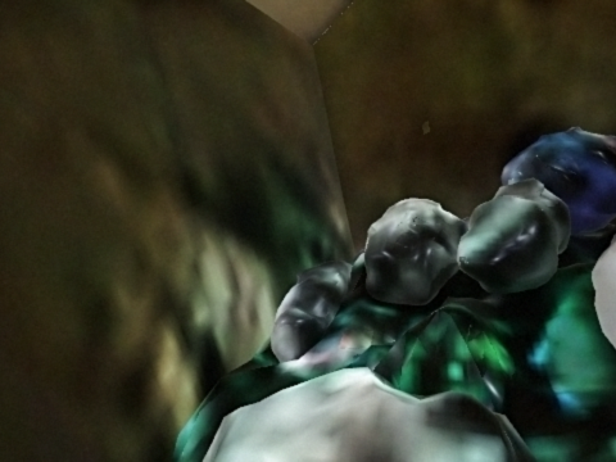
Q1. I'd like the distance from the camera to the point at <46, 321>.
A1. Approximately 4.7in

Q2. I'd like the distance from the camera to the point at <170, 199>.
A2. Approximately 6.6in

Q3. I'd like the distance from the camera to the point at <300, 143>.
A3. Approximately 10.3in

